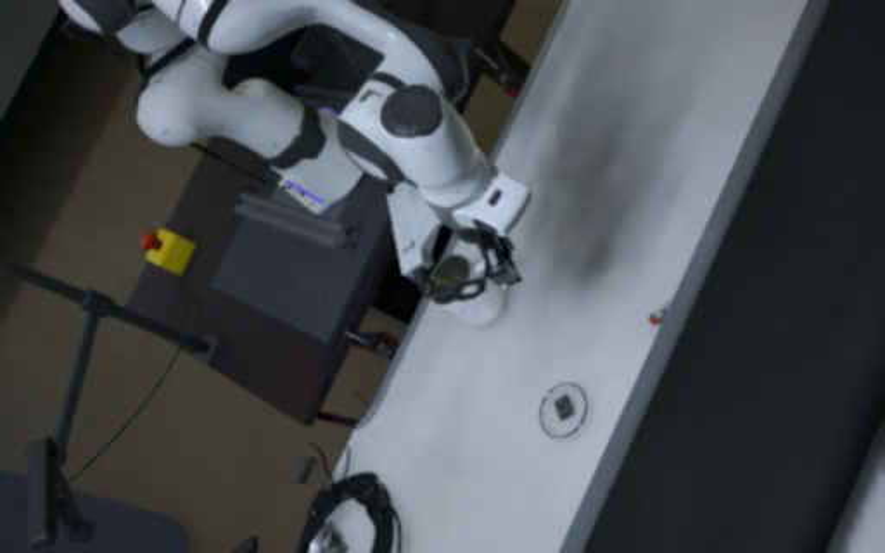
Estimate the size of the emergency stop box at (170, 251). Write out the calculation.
Physical size ~ 10.4 cm
Opposite edges: (141, 237), (188, 260)
Size in the image = sqrt((188 - 141)**2 + (260 - 237)**2) = 52 px
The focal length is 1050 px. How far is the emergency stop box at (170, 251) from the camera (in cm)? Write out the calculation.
Depth = focal length * physical size / size in the image = 1050 * 10.4 / 52 = 210.0 cm
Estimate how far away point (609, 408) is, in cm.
142.5
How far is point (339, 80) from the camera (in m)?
2.040
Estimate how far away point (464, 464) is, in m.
1.561
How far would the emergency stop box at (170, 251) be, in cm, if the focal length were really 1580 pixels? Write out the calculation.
Depth = focal length * physical size / size in the image = 1580 * 10.4 / 52 = 316.0 cm
